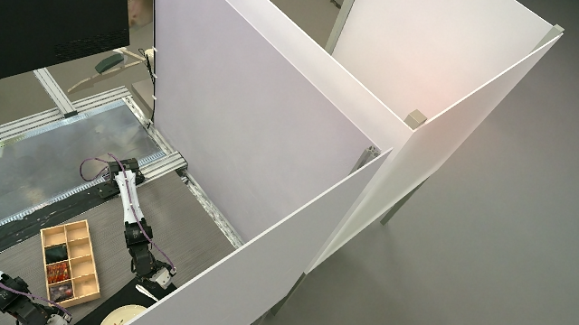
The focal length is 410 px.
farther one between the surface at <318, 271> and the wooden compartment box located at <79, 267>	the surface at <318, 271>
lens-to-dark green rolled tie located at <59, 251> distance	1.5 m
the grey patterned rolled tie located at <61, 293> depth (from camera)	1.4 m
the orange patterned rolled tie located at <55, 272> range from camera	1.4 m
farther of the surface at <344, 248> and the surface at <87, 3>	the surface at <344, 248>
the surface at <27, 148> camera range	1.8 m
the surface at <277, 319>/the surface at <76, 153> closer to camera	the surface at <76, 153>
